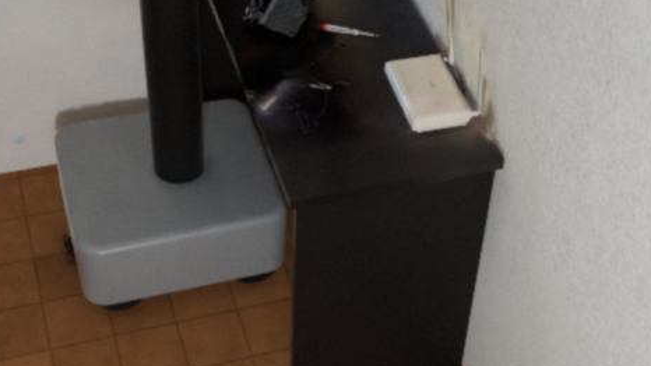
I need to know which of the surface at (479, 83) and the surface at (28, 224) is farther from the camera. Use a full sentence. Of the surface at (479, 83) and the surface at (28, 224), the more distant from the viewpoint is the surface at (28, 224).
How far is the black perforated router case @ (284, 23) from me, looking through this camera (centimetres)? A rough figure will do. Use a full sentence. The black perforated router case @ (284, 23) has a depth from the camera of 282 cm.
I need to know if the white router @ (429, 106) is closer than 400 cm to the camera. yes
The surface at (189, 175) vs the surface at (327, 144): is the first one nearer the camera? no
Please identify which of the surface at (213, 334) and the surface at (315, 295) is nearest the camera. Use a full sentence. Weighing the surface at (213, 334) against the surface at (315, 295) for camera distance, the nearer is the surface at (315, 295).
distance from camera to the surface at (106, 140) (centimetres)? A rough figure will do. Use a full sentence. Relative to the camera, the surface at (106, 140) sits at a depth of 325 cm.
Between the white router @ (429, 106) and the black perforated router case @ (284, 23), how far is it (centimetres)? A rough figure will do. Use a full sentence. The real-world distance between the black perforated router case @ (284, 23) and the white router @ (429, 106) is approximately 44 cm.
